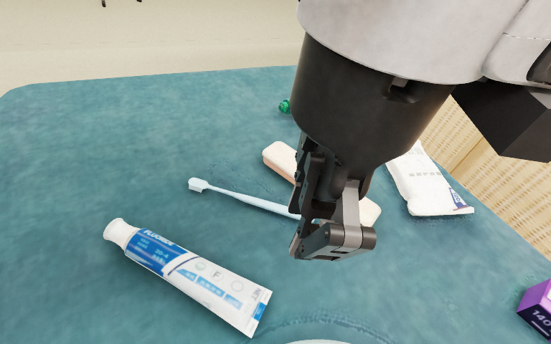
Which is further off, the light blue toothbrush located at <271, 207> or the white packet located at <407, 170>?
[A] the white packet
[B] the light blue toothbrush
A
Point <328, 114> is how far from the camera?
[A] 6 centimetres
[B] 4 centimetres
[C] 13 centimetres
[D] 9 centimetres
C
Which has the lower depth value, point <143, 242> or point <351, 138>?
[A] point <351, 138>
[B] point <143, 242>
A
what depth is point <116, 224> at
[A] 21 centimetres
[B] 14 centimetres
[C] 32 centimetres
C
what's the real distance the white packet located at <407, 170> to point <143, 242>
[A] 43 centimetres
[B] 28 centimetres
A
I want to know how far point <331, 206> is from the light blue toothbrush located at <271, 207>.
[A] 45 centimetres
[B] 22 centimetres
B
